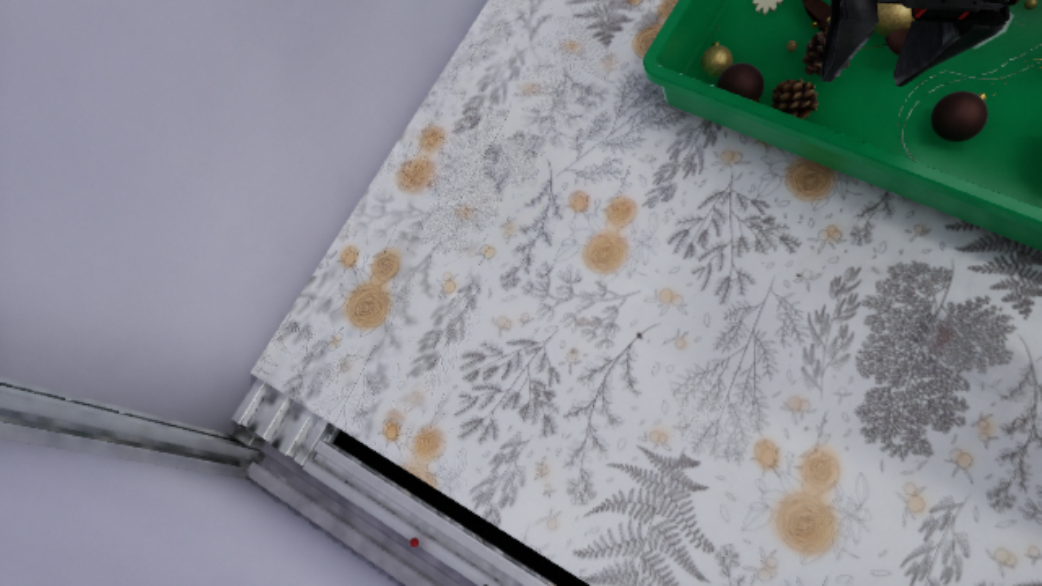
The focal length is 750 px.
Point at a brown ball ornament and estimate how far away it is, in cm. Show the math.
Pixel: (961, 121)
Edges: (959, 91), (959, 141)
Size in the image = 141 - 91 = 50 px
Real size ≈ 3.9 cm
Depth = focal length * real size / size in the image = 750 * 3.9 / 50 = 58.5 cm
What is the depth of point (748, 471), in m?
0.57
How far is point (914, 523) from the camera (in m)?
0.54
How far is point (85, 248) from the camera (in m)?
0.50
